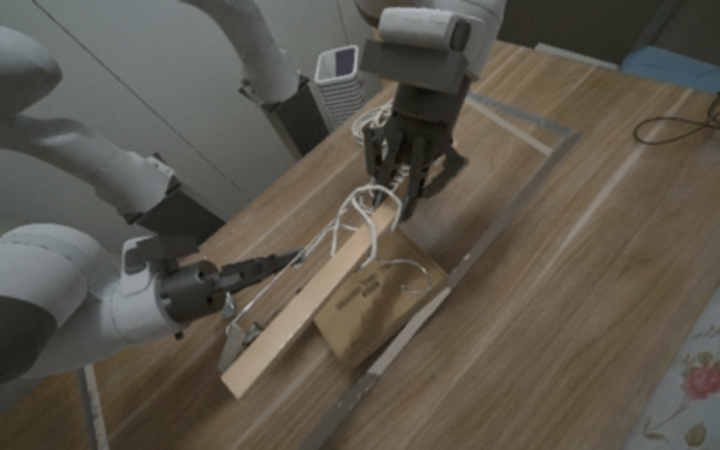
What's the depth to the wooden bar located at column 259, row 343? Round it. Tell me briefly.
The camera is 24 centimeters from the wooden bar located at column 259, row 343.
What's the depth to the spot at pixel column 688, row 363? Round it. Tell me briefly.
The camera is 32 centimeters from the spot at pixel column 688, row 363.
What's the depth to the spot at pixel column 319, row 13? Round it. Tell me briefly.
The camera is 133 centimeters from the spot at pixel column 319, row 13.
What's the depth to the spot at pixel column 159, row 303? Round it. Tell me briefly.
The camera is 31 centimeters from the spot at pixel column 159, row 303.
What's the depth to the spot at pixel column 165, row 348? Round it. Tell me briefly.
The camera is 51 centimeters from the spot at pixel column 165, row 348.
What's the depth to the spot at pixel column 644, row 325? Round it. Tell me briefly.
The camera is 36 centimeters from the spot at pixel column 644, row 325.
